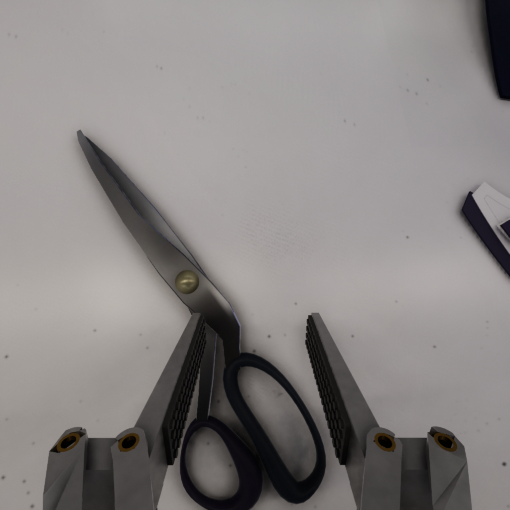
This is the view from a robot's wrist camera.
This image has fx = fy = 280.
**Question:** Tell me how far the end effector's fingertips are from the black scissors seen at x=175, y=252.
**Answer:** 74 millimetres

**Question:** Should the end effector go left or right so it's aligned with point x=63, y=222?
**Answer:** left

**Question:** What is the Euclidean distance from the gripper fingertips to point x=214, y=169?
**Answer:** 128 millimetres

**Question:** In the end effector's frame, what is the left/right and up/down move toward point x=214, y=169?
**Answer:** 33 millimetres to the left; 88 millimetres up

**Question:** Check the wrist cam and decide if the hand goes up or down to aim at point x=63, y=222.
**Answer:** up

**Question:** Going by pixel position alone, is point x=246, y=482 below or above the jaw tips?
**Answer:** below

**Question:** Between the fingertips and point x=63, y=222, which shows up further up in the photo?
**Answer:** point x=63, y=222

